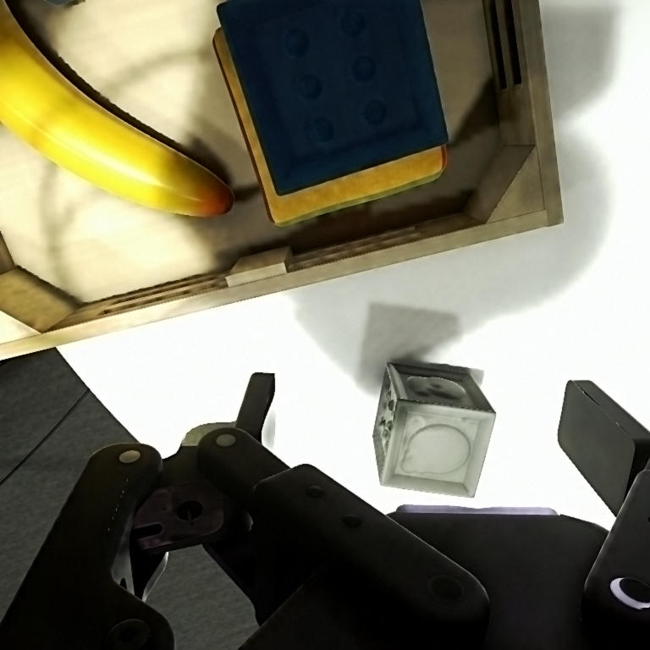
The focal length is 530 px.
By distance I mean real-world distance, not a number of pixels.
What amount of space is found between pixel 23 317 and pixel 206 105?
14.5 centimetres

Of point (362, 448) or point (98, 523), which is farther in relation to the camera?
point (362, 448)

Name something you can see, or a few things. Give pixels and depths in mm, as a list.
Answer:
- grey block [415, 416]: 287 mm
- yellow banana [88, 150]: 255 mm

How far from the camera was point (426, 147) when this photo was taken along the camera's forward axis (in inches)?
6.24

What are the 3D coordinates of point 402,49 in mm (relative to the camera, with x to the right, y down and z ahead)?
(22, -79, 153)

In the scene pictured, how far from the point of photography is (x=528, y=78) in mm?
232

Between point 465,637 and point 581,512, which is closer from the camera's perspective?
point 465,637

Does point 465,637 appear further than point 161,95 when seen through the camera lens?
No

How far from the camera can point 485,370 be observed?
0.334 meters

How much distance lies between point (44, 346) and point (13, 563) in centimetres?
132.0

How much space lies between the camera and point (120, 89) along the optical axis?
0.917 feet

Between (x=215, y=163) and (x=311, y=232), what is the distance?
6.4 cm

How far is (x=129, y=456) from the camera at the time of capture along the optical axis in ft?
0.347

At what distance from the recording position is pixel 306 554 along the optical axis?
0.099 m

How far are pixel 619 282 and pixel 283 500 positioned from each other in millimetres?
296

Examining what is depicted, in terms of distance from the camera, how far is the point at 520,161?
25.0 centimetres

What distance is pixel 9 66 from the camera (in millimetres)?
244

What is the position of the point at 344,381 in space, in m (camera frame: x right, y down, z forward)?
(0.013, 0.036, 0.337)
